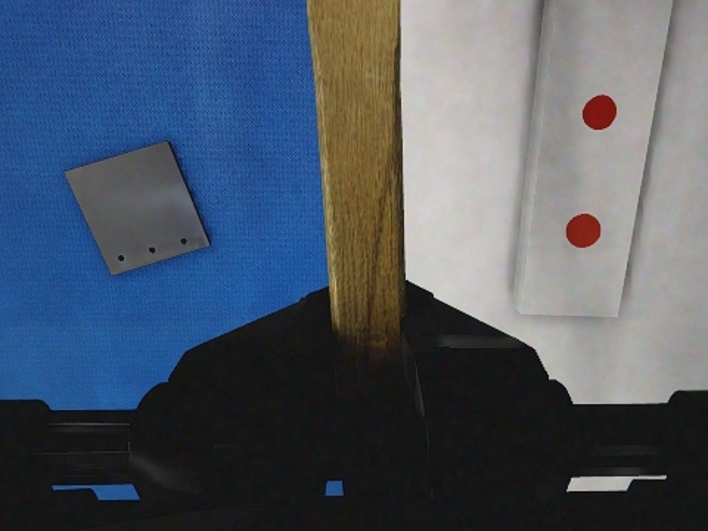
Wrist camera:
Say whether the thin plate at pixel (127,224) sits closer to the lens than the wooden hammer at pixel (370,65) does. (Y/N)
N.
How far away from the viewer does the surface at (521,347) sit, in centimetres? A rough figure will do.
9
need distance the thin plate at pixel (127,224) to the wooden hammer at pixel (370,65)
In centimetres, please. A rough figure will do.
22
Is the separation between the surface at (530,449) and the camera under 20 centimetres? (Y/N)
Y.
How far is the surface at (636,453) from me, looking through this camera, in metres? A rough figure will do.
0.08
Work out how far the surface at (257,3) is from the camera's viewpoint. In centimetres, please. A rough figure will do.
24
